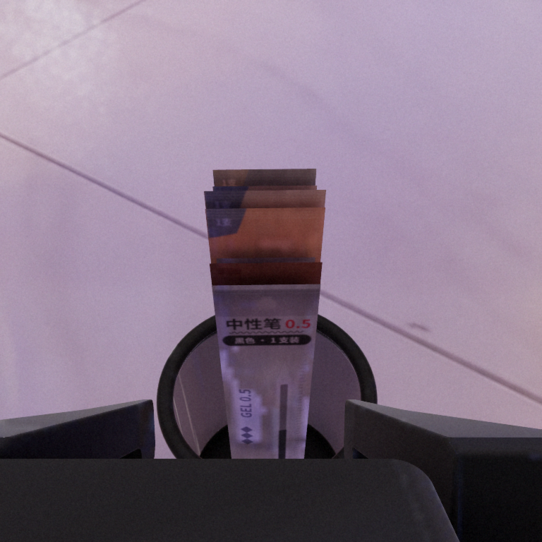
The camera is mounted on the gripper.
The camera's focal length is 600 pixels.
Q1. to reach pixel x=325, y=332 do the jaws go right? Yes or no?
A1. Yes

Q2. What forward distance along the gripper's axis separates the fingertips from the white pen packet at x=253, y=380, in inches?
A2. 2.3 inches

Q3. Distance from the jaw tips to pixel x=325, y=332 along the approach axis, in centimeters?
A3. 11.8 centimeters

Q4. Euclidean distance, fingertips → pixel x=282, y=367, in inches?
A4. 2.2 inches

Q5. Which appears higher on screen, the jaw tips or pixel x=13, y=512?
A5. The jaw tips

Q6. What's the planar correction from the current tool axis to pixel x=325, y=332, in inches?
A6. 1.2 inches right and 0.6 inches down

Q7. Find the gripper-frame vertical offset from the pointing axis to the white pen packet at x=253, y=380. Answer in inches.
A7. 0.5 inches down

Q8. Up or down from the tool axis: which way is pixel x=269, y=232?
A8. Up

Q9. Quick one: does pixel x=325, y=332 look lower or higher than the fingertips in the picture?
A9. Higher

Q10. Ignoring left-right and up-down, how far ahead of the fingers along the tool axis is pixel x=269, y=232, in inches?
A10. 1.7 inches

